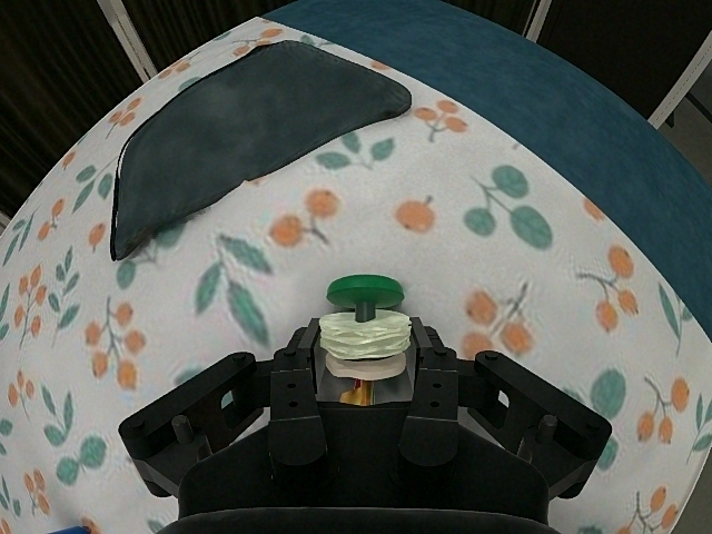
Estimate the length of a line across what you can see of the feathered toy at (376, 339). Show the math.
Physical size ≈ 3.9 cm
Edge pixels: (320, 339), (409, 339)
Size in pixels = 409 - 320 = 89 px
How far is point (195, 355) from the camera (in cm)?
16.2
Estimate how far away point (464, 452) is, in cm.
6.1
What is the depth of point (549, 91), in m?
0.245
